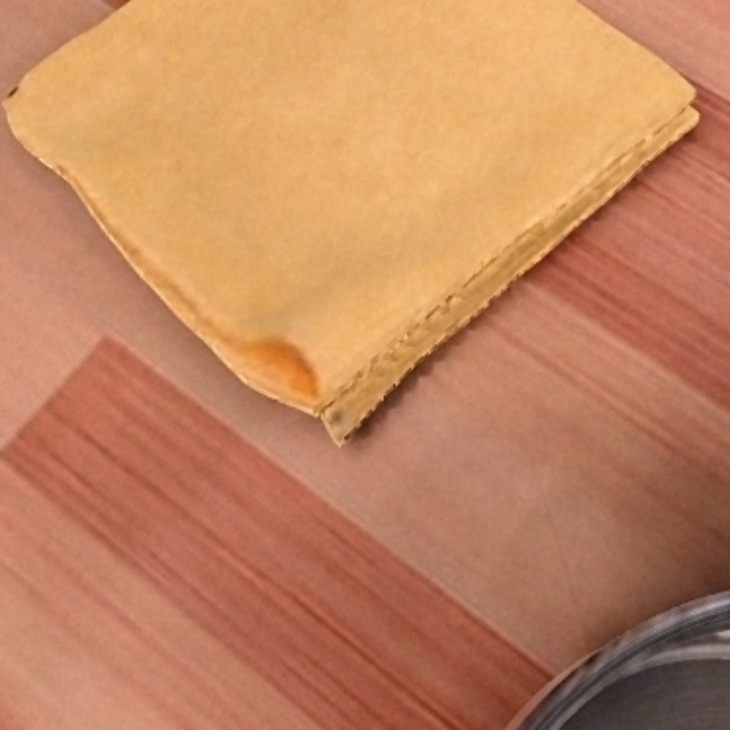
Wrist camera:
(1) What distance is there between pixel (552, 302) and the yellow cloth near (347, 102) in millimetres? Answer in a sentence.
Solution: The 3D distance between pixel (552, 302) and the yellow cloth near (347, 102) comes to 59mm.
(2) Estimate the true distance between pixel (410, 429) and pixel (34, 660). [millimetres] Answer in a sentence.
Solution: Pixel (410, 429) and pixel (34, 660) are 79mm apart.
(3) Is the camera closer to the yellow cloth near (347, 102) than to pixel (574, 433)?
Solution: no
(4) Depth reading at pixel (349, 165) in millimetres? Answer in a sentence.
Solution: The z-distance from the camera to pixel (349, 165) is 134mm.
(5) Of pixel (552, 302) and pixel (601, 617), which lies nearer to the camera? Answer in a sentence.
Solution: For pixel (552, 302) versus pixel (601, 617), closer to the camera is pixel (601, 617).
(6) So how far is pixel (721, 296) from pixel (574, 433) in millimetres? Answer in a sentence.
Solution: A straight line from pixel (721, 296) to pixel (574, 433) would be 42mm long.
